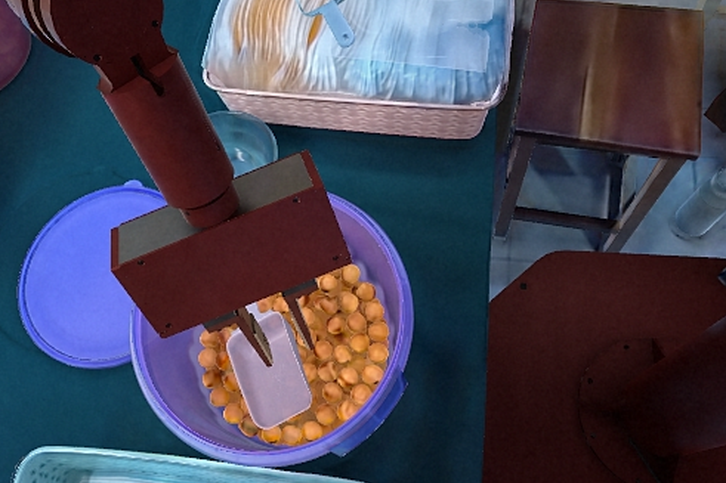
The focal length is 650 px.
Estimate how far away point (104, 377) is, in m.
0.664
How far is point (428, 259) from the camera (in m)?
0.665
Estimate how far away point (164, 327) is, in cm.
44.0
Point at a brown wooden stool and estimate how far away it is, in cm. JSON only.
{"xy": [632, 67], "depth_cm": 108.0}
